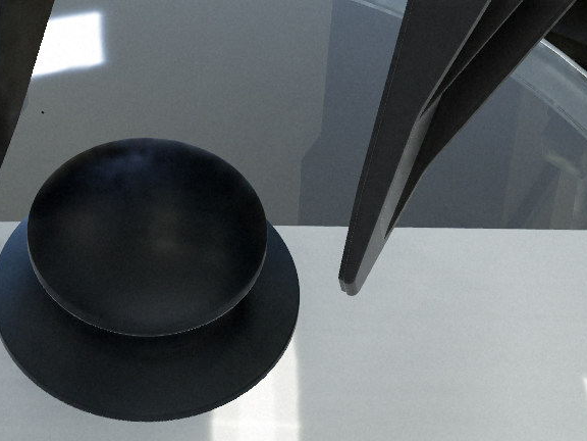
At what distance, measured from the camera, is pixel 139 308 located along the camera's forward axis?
1.865 ft

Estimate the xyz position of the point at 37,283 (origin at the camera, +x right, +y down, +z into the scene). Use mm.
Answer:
(-50, 12, 592)

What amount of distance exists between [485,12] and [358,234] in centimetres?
4.8

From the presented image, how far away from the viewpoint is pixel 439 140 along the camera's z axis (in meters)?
0.588

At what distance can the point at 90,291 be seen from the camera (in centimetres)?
57.0

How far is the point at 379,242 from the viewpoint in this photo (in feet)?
1.901

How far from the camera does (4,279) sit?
596 mm

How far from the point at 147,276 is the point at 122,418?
0.030 metres

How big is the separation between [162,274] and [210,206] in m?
0.018

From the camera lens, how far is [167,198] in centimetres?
57.6

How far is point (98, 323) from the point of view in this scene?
0.571 m

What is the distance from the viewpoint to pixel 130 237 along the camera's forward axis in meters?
0.571

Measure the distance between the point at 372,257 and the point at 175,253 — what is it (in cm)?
3.8

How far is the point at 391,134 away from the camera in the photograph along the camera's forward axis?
0.558 metres

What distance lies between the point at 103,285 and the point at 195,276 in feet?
0.056

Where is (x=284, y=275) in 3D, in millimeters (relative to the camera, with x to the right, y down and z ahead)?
(-2, 11, 600)

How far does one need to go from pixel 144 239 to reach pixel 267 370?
0.038 meters

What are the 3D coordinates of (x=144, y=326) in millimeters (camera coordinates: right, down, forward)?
(-28, 20, 569)
